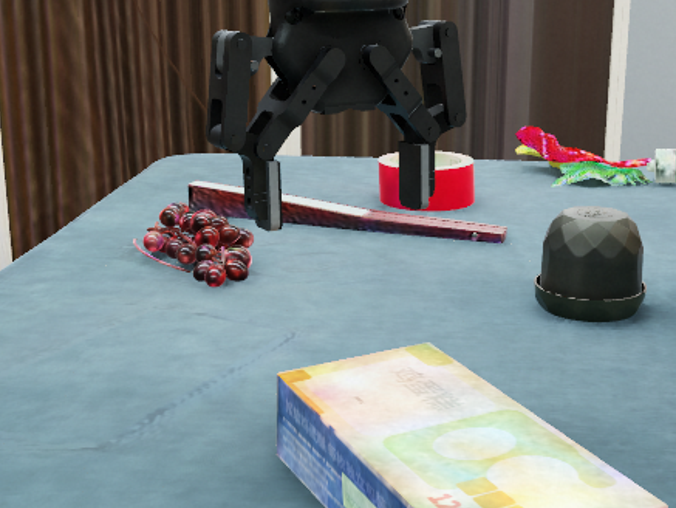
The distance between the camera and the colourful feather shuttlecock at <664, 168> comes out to 119.7 cm.
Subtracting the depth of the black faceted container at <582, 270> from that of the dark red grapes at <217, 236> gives 12.7 cm.
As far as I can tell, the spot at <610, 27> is 169.6 cm from the camera.
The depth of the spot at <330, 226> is 103.4 cm.
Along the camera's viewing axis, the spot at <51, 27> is 129.1 cm out.
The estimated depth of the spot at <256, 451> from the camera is 58.6 cm.
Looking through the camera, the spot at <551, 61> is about 168.9 cm away.
